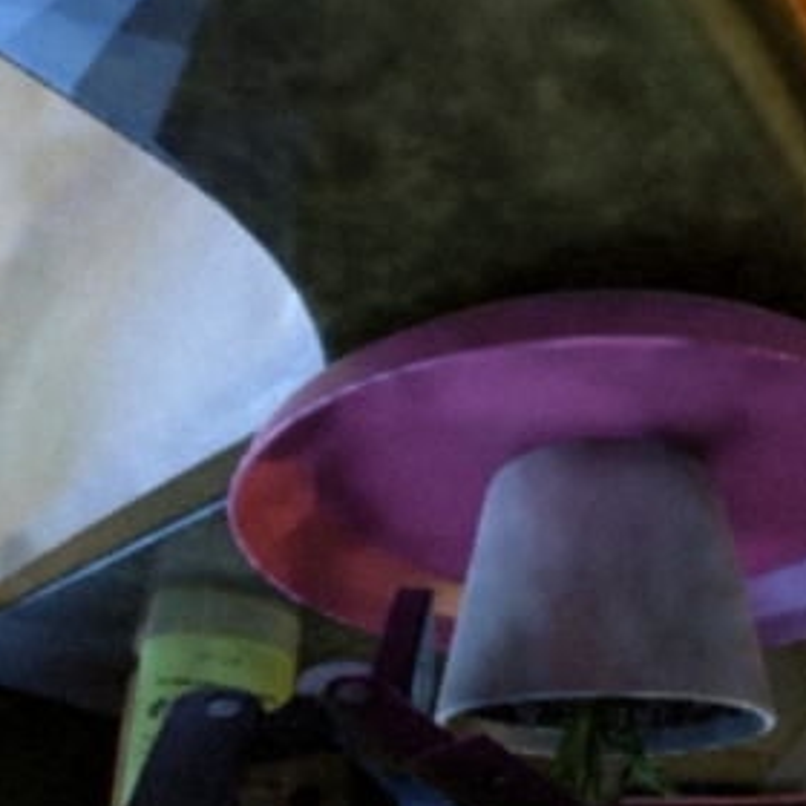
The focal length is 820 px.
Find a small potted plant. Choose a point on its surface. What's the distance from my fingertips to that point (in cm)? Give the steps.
Where the fingertips would meet: at (635, 615), depth ≈ 17.3 cm
Small potted plant: at (568, 528), depth ≈ 17.2 cm
Ahead = object depth − fingertip depth = 17.2 − 17.3 = -0.1 cm
Right of the fingertips ≈ -1.5 cm
Down from the fingertips ≈ -1.9 cm
Straight-line distance = √(ahead² + right² + down²) = √((-0.1)² + (-1.5)² + (-1.9)²) = 2.4 cm
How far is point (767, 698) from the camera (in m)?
0.166
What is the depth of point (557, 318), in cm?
12.3
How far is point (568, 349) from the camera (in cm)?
15.7
